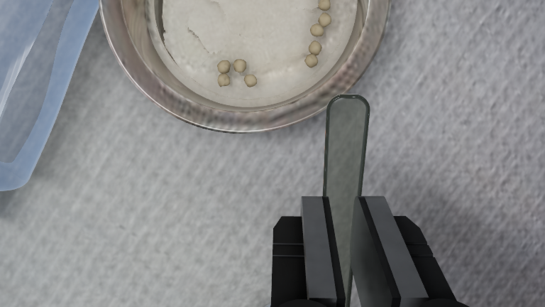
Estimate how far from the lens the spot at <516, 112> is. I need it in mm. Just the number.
249
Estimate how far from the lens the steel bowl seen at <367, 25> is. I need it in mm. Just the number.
210
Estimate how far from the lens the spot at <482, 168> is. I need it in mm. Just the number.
250
